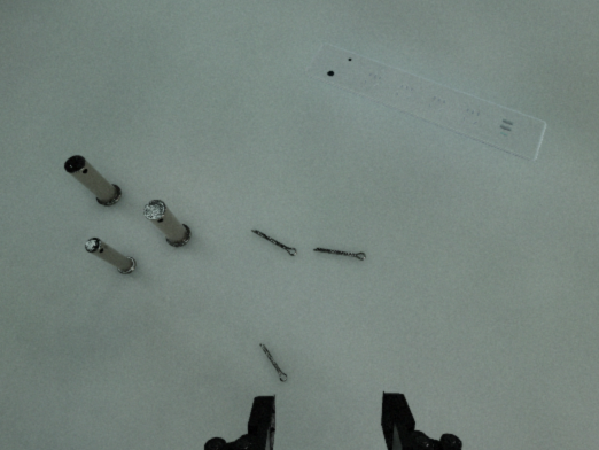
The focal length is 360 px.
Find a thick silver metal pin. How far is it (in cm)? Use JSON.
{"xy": [77, 168], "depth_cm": 33.6}
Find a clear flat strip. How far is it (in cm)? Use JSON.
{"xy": [411, 100], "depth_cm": 44.0}
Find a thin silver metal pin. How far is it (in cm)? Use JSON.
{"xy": [108, 253], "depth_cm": 32.0}
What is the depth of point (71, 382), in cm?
32.5
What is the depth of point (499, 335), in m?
0.338
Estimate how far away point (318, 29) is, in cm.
49.2
